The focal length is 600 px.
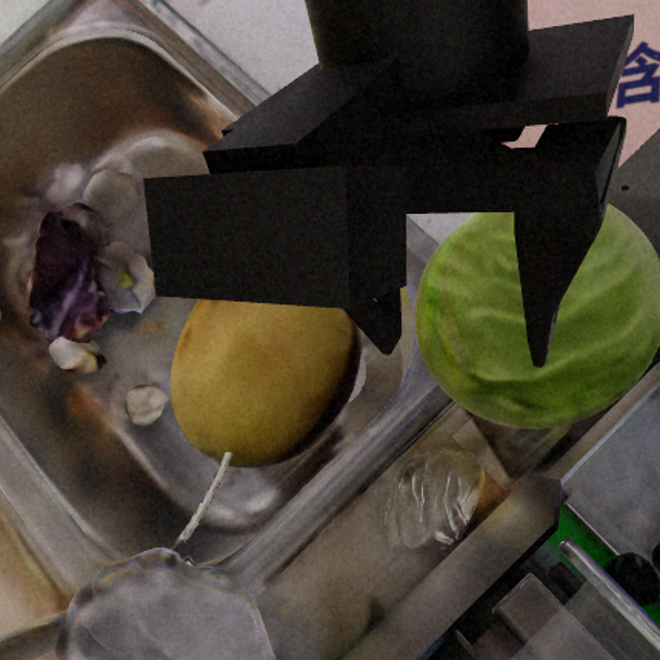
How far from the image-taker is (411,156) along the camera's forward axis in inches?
6.19

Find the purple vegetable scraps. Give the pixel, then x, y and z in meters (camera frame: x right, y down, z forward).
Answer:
(68, 306), at (-0.286, -0.025, 0.658)

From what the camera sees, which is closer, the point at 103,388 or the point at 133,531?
the point at 133,531

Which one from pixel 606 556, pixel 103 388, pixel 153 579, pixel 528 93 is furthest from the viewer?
pixel 103 388

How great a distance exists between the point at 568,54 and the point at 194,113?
1.749ft

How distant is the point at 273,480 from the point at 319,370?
0.17m

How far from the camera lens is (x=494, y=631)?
254mm

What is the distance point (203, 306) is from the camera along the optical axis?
54.1cm

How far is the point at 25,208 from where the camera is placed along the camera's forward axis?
0.67 m

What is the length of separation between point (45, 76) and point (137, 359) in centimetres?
29.9

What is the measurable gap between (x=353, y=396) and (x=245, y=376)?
0.16 metres

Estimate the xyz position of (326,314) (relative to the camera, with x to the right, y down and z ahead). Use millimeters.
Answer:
(-3, -13, 530)

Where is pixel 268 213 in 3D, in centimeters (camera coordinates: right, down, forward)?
(-1.0, -1.9, 10.0)

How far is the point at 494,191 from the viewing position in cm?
15.3

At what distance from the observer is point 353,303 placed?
97 mm

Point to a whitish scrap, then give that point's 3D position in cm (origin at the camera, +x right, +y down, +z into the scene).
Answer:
(142,411), at (-19.7, 8.5, 62.9)

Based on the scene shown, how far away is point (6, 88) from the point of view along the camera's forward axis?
1.851 feet

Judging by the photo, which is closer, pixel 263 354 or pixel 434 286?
pixel 434 286

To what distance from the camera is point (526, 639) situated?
0.744ft

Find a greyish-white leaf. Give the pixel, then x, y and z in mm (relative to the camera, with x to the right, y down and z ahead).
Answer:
[137, 286], at (-217, -48, 678)

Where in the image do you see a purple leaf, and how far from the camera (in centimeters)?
(76, 246), 67.2 centimeters
